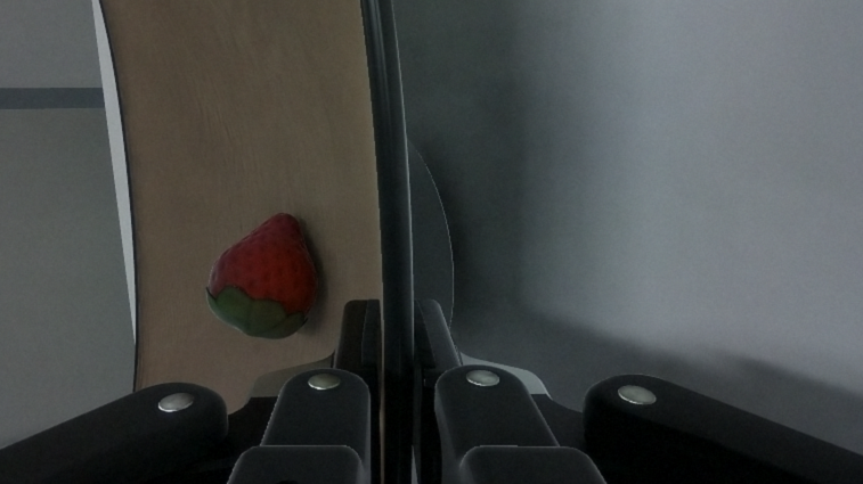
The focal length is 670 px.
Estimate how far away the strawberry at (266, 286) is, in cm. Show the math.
Physical size ≈ 3.2 cm
Edges: (221, 320), (309, 255)
Size in the image = √((309 - 221)² + (320 - 255)²) = 109 px
Distance = focal length × physical size / size in the image = 670 × 3.2 / 109 = 19.7 cm
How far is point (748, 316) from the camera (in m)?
0.11
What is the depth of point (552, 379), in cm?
15.9
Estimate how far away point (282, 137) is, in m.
0.21
